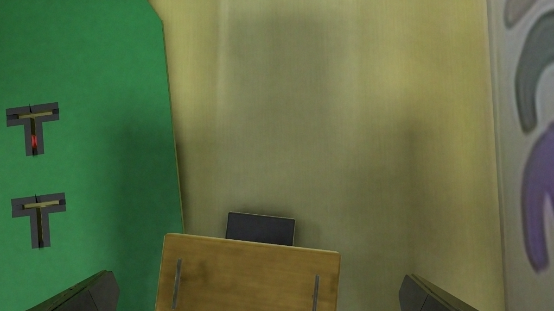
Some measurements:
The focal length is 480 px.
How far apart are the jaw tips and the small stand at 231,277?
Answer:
0.9 in
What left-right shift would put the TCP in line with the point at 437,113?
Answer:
right: 3.3 in
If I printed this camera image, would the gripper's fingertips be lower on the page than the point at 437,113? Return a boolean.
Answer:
true
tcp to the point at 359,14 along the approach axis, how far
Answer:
5.5 in
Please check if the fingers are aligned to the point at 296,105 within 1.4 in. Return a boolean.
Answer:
true
